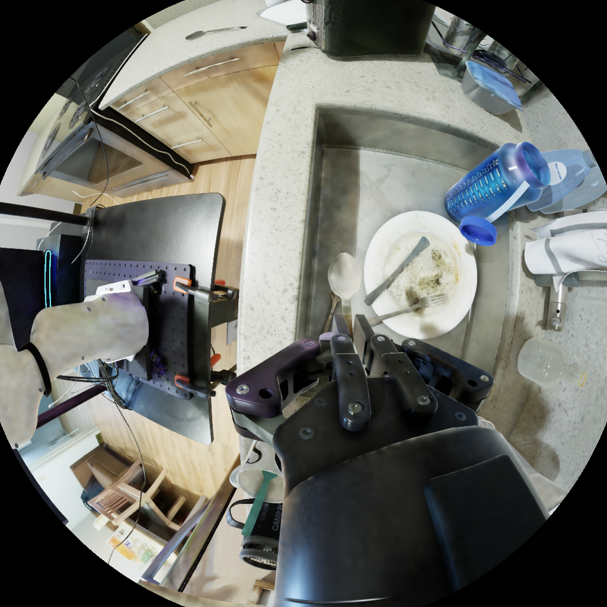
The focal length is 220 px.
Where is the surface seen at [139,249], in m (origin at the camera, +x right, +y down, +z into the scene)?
(-0.394, -0.129, 0.429)

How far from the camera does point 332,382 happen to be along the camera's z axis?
9.3 centimetres

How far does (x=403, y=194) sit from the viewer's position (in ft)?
1.413

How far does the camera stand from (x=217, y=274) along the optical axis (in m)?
1.225

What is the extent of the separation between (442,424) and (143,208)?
2.075 feet

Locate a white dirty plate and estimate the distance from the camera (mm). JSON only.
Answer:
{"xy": [454, 260], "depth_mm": 417}

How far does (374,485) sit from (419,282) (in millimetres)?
473

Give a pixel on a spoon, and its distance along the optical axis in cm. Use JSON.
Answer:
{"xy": [344, 266], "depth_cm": 21.4}

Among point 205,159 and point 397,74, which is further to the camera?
point 205,159

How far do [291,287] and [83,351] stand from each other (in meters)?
0.369

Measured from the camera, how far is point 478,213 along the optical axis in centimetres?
31.4

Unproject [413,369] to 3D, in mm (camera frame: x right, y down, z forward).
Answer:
(48, 29, 88)

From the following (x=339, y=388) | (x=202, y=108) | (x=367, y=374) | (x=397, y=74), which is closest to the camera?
(x=339, y=388)

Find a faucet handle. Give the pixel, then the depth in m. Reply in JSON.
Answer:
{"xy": [555, 309], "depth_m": 0.205}

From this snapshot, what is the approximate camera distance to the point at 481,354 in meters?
0.371

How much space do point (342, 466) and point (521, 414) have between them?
0.568m

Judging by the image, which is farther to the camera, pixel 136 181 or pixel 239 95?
pixel 136 181

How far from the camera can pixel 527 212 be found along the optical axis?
250 mm

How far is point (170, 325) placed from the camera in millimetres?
419

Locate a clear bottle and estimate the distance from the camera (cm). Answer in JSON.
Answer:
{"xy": [548, 370], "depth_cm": 19.5}

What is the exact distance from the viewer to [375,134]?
0.368 meters

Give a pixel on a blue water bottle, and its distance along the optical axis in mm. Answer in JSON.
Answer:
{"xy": [512, 183], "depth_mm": 183}

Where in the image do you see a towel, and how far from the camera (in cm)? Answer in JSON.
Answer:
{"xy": [542, 260], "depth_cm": 19.7}
